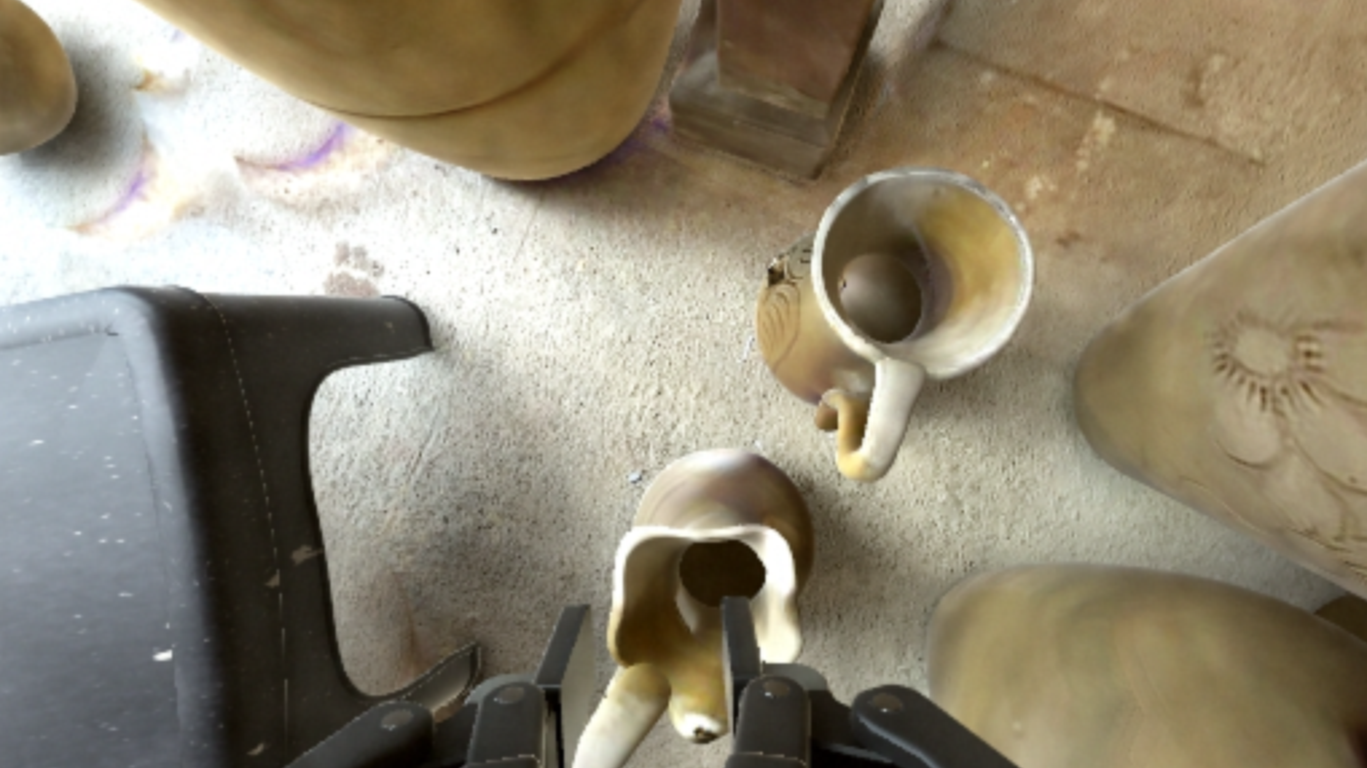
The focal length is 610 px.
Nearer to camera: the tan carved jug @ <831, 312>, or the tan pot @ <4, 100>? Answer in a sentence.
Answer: Of the tan carved jug @ <831, 312> and the tan pot @ <4, 100>, the camera is closer to the tan carved jug.
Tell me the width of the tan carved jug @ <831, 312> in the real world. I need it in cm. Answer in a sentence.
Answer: Measured across, the tan carved jug @ <831, 312> comes to 12.0 cm.
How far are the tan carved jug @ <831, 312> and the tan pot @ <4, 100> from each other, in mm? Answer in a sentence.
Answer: The vector from the tan carved jug @ <831, 312> to the tan pot @ <4, 100> has a length of 783 mm.
